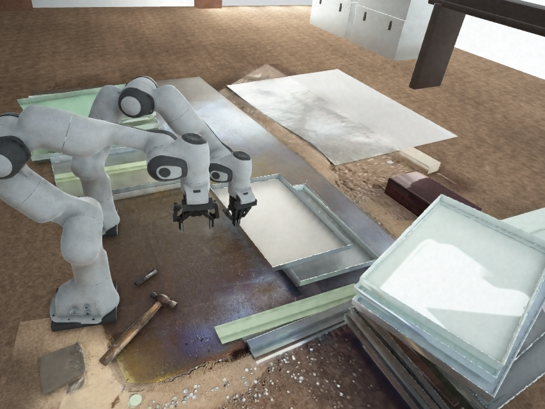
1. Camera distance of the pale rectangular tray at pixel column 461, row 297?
122 centimeters
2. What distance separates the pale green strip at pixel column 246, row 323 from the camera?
144 centimeters
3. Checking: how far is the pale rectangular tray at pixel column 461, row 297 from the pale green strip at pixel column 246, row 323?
70 centimeters
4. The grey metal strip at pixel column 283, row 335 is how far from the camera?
142 centimeters
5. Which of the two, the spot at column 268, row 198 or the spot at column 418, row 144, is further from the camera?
the spot at column 418, row 144
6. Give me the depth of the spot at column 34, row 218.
112 centimeters
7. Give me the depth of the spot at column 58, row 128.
99 centimeters
